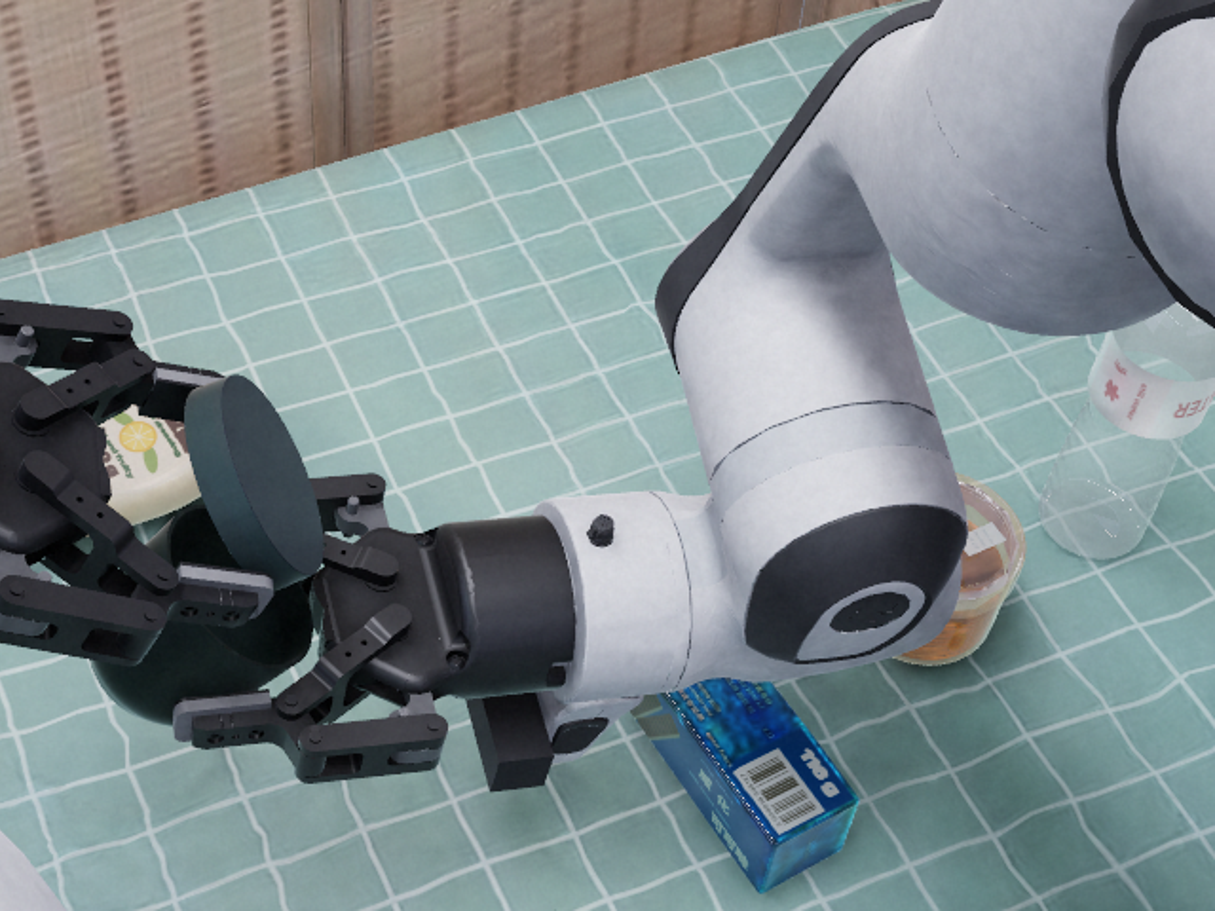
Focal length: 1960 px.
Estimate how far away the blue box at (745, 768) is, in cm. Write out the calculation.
Real size ≈ 6.7 cm
Opposite edges: (696, 804), (805, 727)
Size in pixels = √((805 − 696)² + (804 − 727)²) = 133 px
Distance = focal length × real size ÷ size in pixels = 1960 × 6.7 ÷ 133 = 98.7 cm
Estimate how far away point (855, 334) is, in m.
0.770
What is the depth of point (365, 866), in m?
0.937
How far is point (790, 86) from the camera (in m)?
1.312
